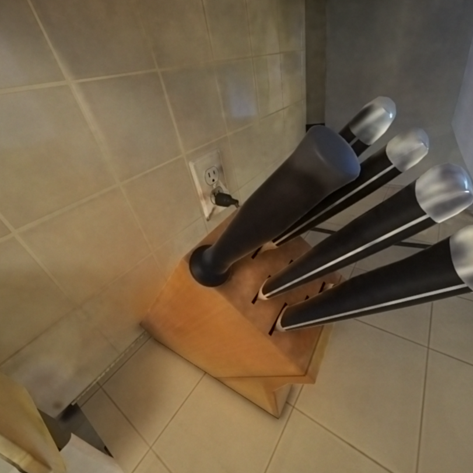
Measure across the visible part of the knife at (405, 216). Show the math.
True span: about 9.1 cm
Edge pixels: (299, 286), (468, 175)
Apparent span = sqrt((468 - 299)^2 + (286 - 175)^2) = 202 px
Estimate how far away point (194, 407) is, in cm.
27.8
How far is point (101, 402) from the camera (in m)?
0.30
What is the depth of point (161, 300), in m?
0.24
